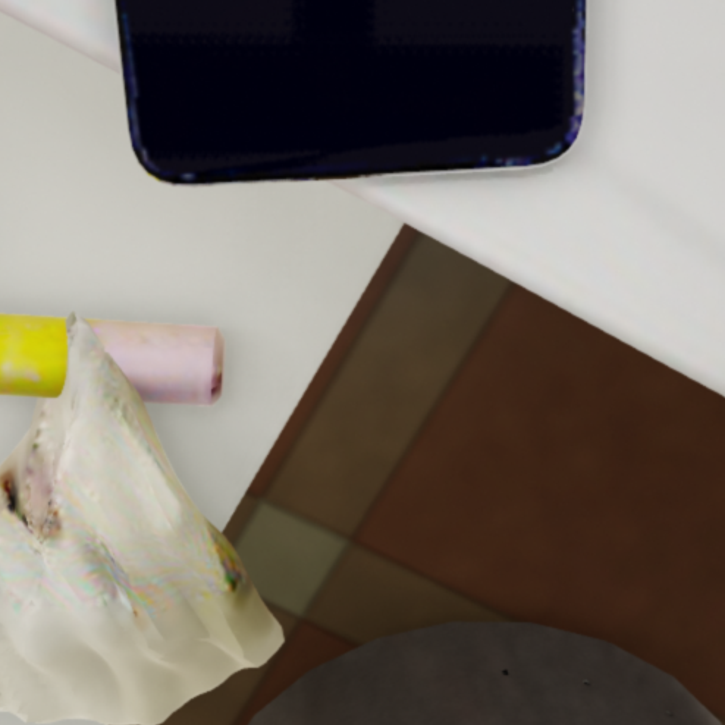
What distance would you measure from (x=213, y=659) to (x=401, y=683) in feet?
1.673

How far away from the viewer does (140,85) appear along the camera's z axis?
0.167 m

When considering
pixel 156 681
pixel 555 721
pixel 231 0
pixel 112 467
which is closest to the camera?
pixel 231 0

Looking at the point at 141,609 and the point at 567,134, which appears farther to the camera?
the point at 141,609

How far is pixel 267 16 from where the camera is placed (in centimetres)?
16.5

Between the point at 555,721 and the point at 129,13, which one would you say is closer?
the point at 129,13

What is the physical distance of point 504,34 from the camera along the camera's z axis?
0.167 metres

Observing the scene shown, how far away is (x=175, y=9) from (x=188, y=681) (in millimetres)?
333

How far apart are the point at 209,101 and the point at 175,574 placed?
0.882 ft

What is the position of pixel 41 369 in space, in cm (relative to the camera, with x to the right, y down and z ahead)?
(-11.8, 0.2, 39.2)

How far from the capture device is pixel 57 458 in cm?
39.6

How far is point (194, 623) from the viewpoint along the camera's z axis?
412 millimetres

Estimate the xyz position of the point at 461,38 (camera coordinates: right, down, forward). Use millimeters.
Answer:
(15, -51, 167)

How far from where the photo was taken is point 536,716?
0.857 m

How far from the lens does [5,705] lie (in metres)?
0.443

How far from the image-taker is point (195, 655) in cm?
42.3

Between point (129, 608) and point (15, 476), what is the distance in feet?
0.218

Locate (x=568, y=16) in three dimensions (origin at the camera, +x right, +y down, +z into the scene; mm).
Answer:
(32, -54, 167)

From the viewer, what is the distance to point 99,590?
0.408 m

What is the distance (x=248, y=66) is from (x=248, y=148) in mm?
13

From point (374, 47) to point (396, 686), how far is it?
0.813 meters

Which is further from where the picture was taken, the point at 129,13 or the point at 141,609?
the point at 141,609

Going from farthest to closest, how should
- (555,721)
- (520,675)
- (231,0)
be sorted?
(520,675)
(555,721)
(231,0)
